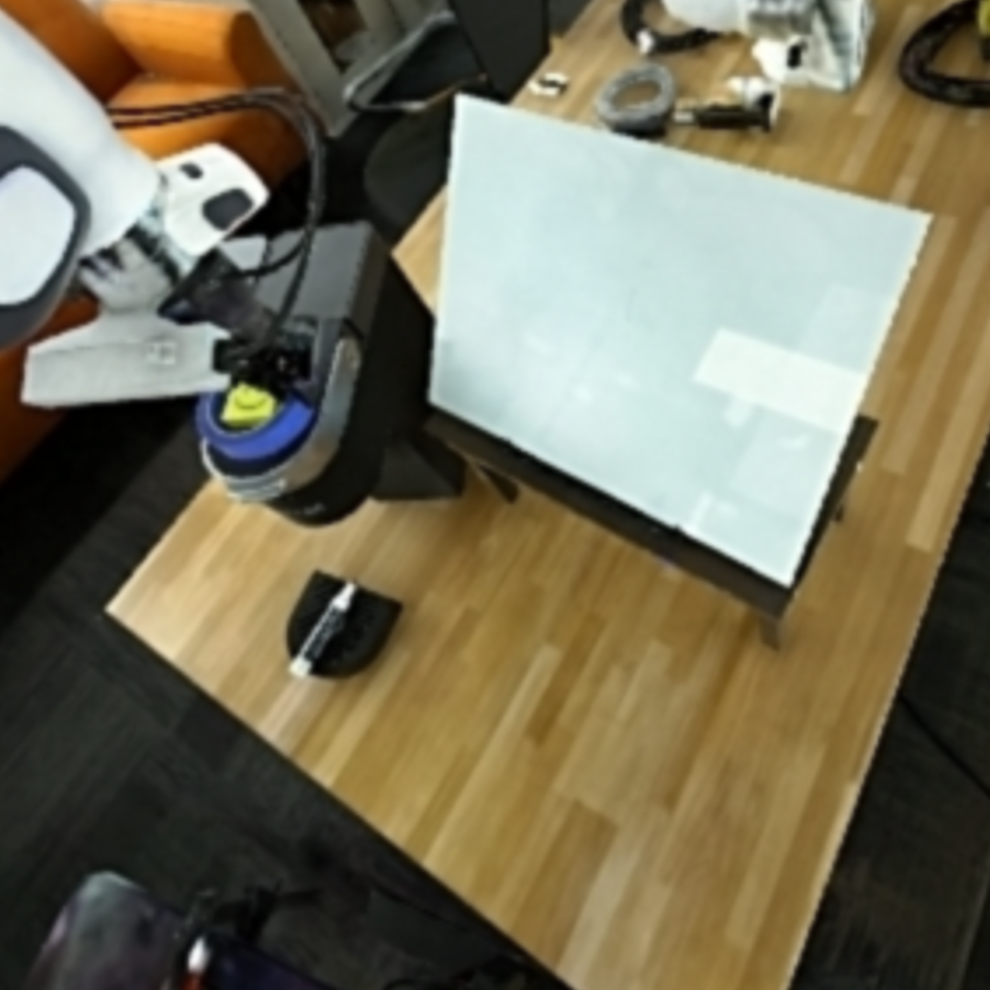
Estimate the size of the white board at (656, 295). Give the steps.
Real span ≈ 30.6 cm
Edge pixels: (603, 503), (693, 154)
Span in the image = √((693 − 603)² + (503 − 154)²) = 360 px
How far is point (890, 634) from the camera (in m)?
0.72
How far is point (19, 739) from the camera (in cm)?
170.6
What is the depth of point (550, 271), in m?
0.61
